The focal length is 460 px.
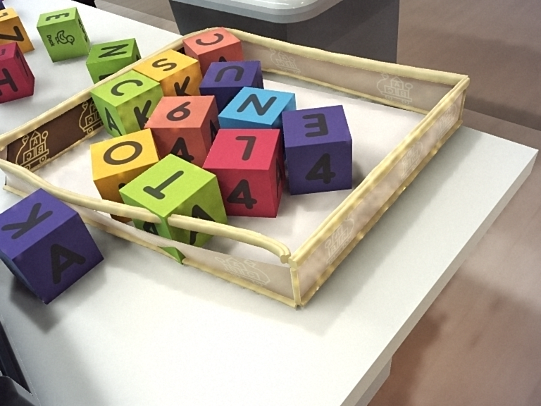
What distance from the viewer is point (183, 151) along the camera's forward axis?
0.388 m

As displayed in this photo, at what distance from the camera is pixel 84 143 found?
45.8 cm

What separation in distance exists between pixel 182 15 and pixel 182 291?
0.949 metres

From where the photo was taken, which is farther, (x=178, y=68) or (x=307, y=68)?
(x=307, y=68)

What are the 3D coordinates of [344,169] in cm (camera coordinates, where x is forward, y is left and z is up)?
(35.0, -5.7, 2.6)

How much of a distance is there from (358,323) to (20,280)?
0.245 m

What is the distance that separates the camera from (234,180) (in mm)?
330

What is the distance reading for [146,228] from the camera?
0.330m

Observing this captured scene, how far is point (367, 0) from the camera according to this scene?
3.793ft

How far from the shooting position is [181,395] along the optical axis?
0.258 m

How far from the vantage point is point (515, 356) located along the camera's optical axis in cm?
101.0

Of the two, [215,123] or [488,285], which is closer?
[215,123]

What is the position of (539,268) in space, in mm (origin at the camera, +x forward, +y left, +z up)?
(1170, -690, -167)

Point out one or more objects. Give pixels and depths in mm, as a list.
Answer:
- purple block (44,224): 303 mm
- pink block (249,160): 328 mm
- green letter block (58,29): 595 mm

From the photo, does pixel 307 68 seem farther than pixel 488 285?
No

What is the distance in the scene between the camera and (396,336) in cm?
27.5

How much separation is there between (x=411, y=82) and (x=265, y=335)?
26.8 cm

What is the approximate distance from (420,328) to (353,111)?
798mm
